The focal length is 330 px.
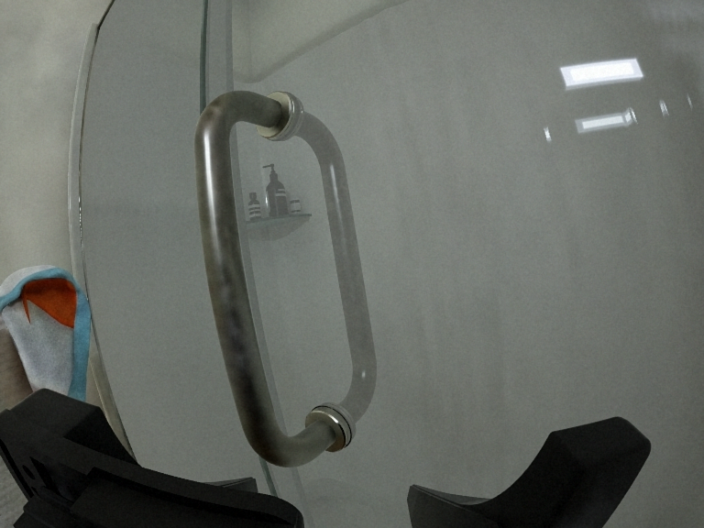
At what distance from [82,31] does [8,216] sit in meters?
0.645

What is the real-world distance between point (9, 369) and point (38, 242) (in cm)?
59.0

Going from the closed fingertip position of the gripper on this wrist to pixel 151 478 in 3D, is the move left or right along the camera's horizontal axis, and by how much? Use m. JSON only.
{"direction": "left", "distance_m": 0.017}

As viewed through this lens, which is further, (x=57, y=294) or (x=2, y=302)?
(x=57, y=294)

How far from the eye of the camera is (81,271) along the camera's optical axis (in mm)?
668

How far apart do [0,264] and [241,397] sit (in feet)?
2.891

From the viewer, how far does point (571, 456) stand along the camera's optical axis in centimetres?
3.8

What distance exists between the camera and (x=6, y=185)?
503 mm

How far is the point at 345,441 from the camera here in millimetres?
185

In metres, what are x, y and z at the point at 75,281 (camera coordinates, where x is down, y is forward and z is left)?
(0.023, 0.329, 0.360)

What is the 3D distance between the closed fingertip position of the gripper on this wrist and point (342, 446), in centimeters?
5.7

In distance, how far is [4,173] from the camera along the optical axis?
1.617 ft

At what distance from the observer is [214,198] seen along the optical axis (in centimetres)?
14.1

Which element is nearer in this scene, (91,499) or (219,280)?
(91,499)

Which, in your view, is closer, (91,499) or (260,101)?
(91,499)

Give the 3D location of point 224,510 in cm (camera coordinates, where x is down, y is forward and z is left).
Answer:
(3.0, 3.0, 1.5)

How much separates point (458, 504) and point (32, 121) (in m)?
1.122

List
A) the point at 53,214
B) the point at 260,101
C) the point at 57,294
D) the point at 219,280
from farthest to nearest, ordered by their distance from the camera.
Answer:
1. the point at 53,214
2. the point at 57,294
3. the point at 260,101
4. the point at 219,280

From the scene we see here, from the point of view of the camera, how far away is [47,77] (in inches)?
22.26

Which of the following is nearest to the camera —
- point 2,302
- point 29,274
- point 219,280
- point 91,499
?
point 91,499

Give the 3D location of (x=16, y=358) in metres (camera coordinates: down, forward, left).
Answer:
(0.107, 0.227, 0.379)

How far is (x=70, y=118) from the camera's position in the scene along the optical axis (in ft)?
2.131

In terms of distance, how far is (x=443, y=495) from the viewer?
9.4 cm

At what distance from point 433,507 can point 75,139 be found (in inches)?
42.06

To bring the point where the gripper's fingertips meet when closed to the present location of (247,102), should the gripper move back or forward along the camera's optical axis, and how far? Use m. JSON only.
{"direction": "forward", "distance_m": 0.031}

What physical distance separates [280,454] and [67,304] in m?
0.376

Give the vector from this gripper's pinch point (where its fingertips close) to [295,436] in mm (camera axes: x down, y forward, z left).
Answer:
(-7, 41, 23)
